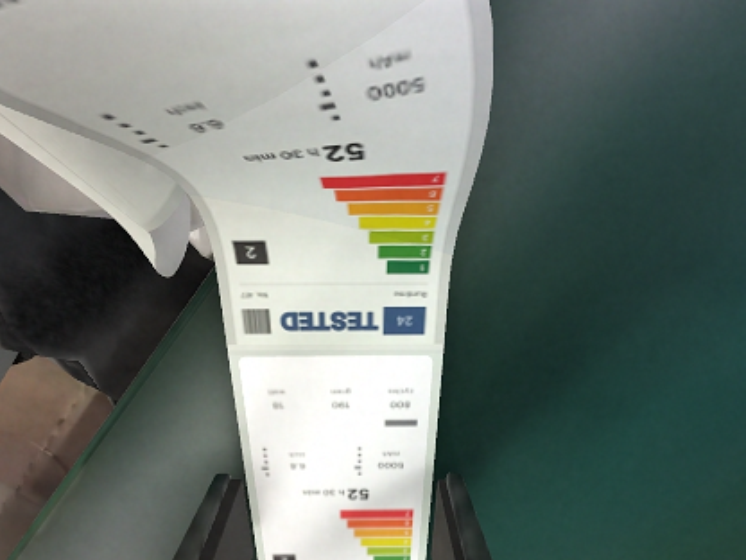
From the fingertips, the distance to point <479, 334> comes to 2.4 inches.
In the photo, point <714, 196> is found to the right of the gripper.
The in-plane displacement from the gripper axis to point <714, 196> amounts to 3.3 inches right and 3.3 inches up.
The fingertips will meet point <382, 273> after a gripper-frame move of 0.4 inches right, 2.7 inches up and 0.2 inches forward.
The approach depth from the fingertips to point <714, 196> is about 0.5 inches.
